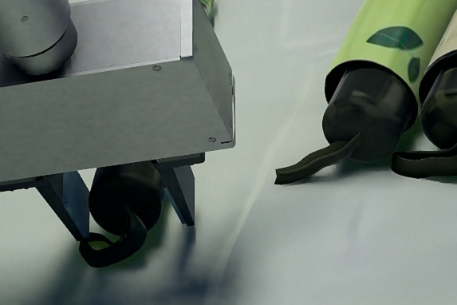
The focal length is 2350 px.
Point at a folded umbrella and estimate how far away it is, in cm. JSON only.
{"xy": [376, 122], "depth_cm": 124.1}
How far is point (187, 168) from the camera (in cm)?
125.0
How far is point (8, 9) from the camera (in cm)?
108.4
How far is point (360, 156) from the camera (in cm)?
125.8
